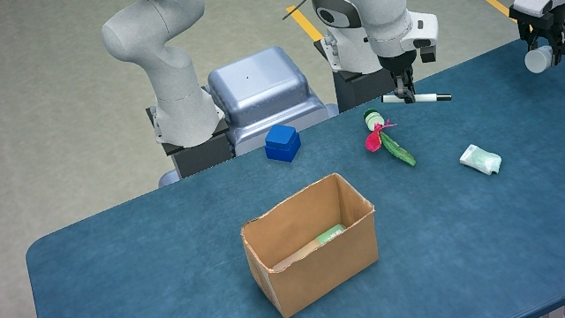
Along the camera's viewing axis, the blue toy block @ [278, 135] is 5.9 feet out.
The segment joining the blue toy block @ [278, 135] and the feathered shuttlecock @ [373, 119] has a length of 0.8 feet.
The distance between the camera and the brown cardboard box @ [281, 238] comes out to 5.1 feet.
